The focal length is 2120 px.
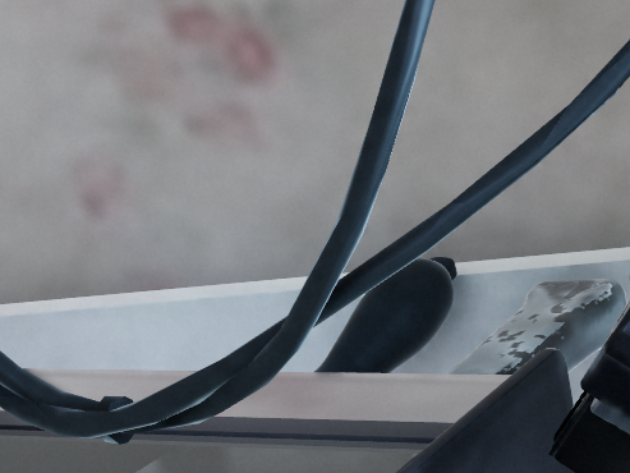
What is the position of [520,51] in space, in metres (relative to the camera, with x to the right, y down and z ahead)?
(0.071, -0.063, 0.727)

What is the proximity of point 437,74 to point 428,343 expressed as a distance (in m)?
0.095

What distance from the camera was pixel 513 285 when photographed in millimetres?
702

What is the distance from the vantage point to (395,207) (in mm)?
756

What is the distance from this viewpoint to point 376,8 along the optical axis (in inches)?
29.04

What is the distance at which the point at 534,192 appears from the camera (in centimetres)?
74.0

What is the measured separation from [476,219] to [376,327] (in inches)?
3.81

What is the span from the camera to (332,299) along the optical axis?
38.1cm

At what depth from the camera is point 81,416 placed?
16.25 inches

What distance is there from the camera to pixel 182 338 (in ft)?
2.434

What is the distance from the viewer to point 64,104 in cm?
78.1

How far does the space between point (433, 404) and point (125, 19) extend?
25.8 cm

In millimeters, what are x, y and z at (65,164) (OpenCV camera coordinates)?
(-92, -27, 788)

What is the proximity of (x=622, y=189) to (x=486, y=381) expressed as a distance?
180mm

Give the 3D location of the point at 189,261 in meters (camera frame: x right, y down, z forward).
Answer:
(-0.046, 0.009, 0.784)

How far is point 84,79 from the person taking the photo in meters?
0.776

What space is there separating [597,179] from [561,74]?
0.039 metres
